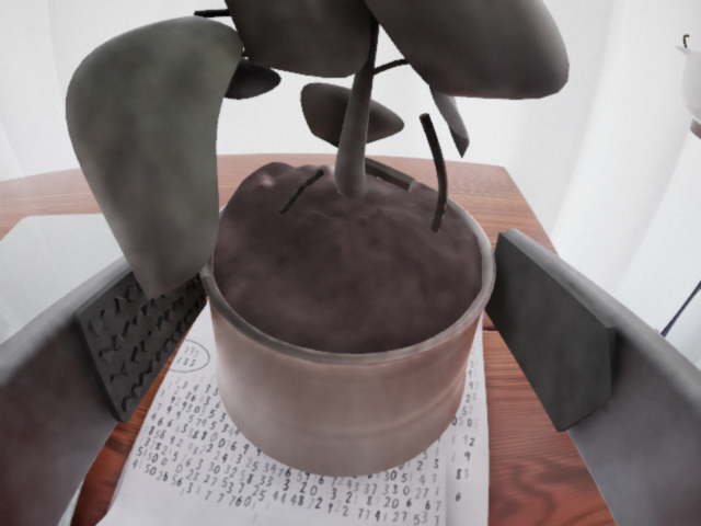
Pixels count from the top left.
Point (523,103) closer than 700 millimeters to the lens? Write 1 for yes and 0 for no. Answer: 1
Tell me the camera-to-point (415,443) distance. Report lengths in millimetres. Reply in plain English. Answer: Relative to the camera, point (415,443) sits at a depth of 94 millimeters.
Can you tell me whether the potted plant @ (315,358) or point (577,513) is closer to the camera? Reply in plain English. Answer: Between the potted plant @ (315,358) and point (577,513), the lens is nearest to the potted plant @ (315,358).
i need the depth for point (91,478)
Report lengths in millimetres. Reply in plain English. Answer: The range from the camera to point (91,478) is 119 millimeters.
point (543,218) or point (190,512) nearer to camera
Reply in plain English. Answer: In this photo, of point (543,218) and point (190,512), the one closer to the camera is point (190,512).
